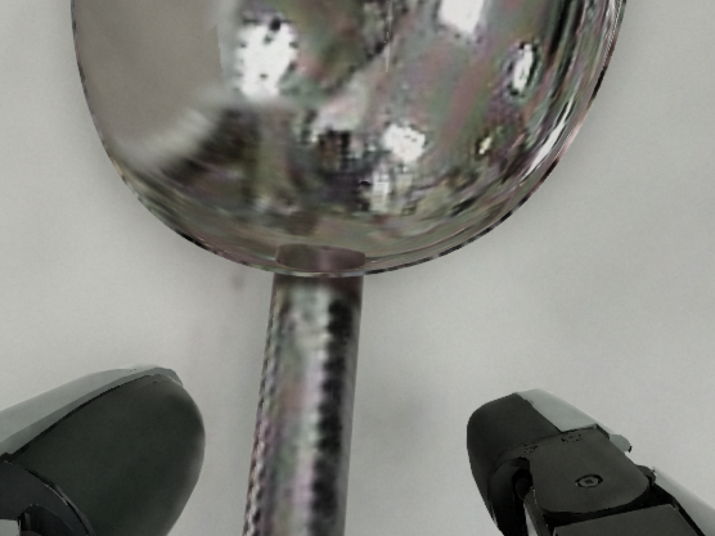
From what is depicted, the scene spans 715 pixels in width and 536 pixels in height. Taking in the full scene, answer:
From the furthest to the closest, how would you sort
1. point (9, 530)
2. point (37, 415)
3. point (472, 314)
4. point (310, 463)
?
1. point (472, 314)
2. point (310, 463)
3. point (37, 415)
4. point (9, 530)

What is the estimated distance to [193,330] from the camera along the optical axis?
24.7 centimetres

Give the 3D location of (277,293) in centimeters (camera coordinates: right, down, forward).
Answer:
(-1.4, 0.5, 18.5)

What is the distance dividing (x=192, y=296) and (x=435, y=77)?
0.254ft

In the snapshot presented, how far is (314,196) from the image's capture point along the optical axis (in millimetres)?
224

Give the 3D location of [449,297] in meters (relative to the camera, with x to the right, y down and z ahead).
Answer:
(0.021, 0.007, 0.236)

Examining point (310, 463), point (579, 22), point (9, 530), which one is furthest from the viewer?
point (579, 22)

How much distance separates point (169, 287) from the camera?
0.247 metres

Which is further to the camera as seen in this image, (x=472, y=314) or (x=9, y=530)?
(x=472, y=314)

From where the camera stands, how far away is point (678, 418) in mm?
229

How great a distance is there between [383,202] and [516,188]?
0.034 m

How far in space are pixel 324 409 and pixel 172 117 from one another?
7.5cm

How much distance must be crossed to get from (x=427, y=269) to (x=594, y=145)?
4.7cm

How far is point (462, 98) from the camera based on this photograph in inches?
8.93

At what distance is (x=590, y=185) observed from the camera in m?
0.228

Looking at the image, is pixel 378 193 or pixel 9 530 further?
pixel 378 193

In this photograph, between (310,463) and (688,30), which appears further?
(688,30)

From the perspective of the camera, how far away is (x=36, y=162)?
25.0 centimetres

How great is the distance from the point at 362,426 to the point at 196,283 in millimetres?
52

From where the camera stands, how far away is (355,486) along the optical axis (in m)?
0.243

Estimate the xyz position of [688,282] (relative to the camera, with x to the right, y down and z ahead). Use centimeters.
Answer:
(7.4, 0.3, 22.6)

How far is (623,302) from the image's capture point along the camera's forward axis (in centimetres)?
22.9

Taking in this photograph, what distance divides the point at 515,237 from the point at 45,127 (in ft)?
0.378
